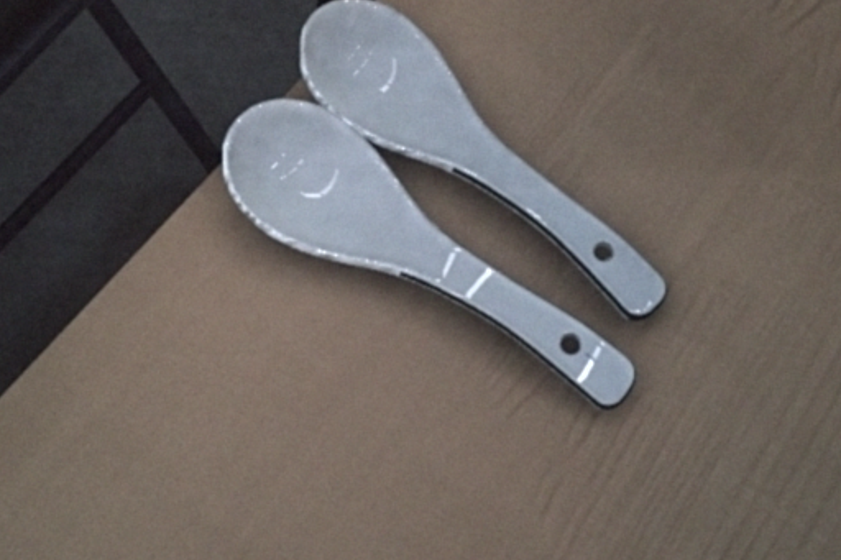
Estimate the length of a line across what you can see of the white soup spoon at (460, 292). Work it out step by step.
Physical size ≈ 13.5 cm
Opposite edges: (234, 123), (615, 408)
Apparent size = √((615 − 234)² + (408 − 123)²) = 476 px
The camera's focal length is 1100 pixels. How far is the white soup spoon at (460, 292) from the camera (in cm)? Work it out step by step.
Depth = focal length × physical size ÷ apparent size = 1100 × 13.5 ÷ 476 = 31.2 cm
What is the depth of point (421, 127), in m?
0.339
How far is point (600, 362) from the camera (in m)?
0.295
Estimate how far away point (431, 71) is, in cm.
34.9
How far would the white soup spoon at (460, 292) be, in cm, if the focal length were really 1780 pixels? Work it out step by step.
Depth = focal length × physical size ÷ apparent size = 1780 × 13.5 ÷ 476 = 50.5 cm
